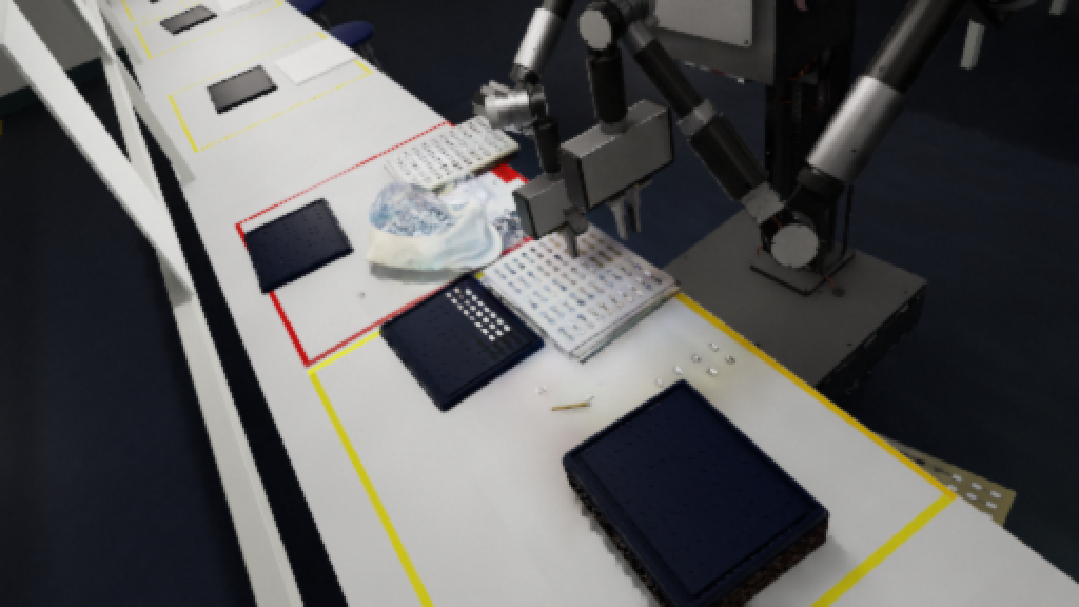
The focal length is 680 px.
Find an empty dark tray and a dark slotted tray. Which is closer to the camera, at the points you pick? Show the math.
Empty dark tray: pixel (671, 477), depth ≈ 83.2 cm
Dark slotted tray: pixel (439, 336), depth ≈ 118.5 cm
Comparison: 83.2 < 118.5
Answer: empty dark tray
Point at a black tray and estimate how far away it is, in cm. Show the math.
Location: (304, 249)
Edge pixels: (253, 264), (339, 223)
Span in the image = sqrt((339 - 253)^2 + (264 - 223)^2) = 95 px
Physical span ≈ 20.2 cm
Distance from the camera = focal length * physical span / span in the image = 680 * 20.2 / 95 = 144.6 cm
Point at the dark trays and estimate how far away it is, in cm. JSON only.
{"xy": [814, 540], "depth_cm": 77.6}
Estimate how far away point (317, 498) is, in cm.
100.4
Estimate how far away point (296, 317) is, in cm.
132.7
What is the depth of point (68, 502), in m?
2.133
